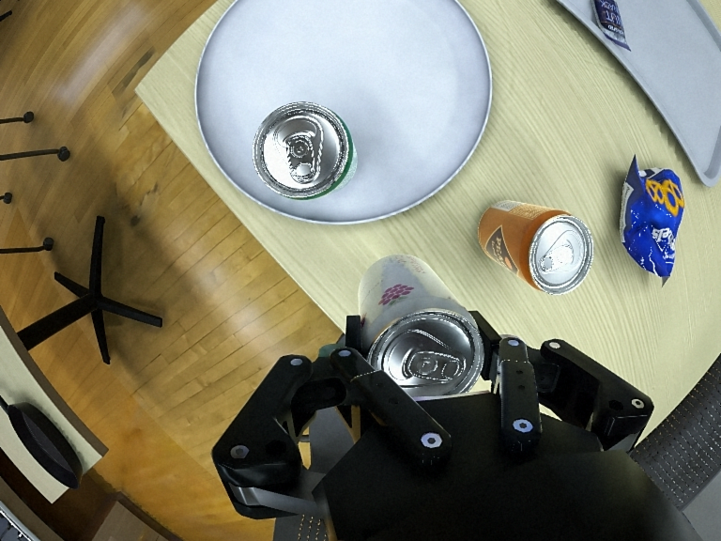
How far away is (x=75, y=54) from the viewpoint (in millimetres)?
798

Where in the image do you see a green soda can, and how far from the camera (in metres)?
(283, 151), 0.165 metres

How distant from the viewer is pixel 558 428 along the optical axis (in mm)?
74

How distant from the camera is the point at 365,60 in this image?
237 millimetres

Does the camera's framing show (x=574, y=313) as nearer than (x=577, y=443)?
No

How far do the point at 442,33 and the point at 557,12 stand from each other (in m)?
0.145

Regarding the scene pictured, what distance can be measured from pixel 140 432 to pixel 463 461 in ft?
6.419

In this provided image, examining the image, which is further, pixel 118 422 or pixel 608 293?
pixel 118 422

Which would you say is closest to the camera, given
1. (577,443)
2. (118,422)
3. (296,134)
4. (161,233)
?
(577,443)

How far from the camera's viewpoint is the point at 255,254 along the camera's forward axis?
1029 millimetres

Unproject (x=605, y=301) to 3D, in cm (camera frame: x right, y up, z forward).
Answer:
(28.9, -3.6, 29.9)

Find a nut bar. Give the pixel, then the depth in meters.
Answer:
(612, 31), 0.196 meters

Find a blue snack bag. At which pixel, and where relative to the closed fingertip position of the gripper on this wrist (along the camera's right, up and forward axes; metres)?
[661,200], offset (0.267, 0.099, 0.039)

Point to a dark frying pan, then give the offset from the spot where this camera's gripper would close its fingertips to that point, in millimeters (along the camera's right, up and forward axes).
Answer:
[54, 453], offset (-783, -420, 264)

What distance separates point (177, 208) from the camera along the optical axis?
99.2cm

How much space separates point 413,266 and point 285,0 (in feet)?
0.896

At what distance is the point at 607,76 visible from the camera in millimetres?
229

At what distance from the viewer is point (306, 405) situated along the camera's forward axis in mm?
114

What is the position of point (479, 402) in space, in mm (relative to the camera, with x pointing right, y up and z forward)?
(38, -42, 92)

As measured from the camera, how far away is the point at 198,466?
4.447 feet

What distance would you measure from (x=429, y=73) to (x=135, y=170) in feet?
3.831

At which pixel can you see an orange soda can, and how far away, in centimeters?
(524,235), 18.7 centimeters
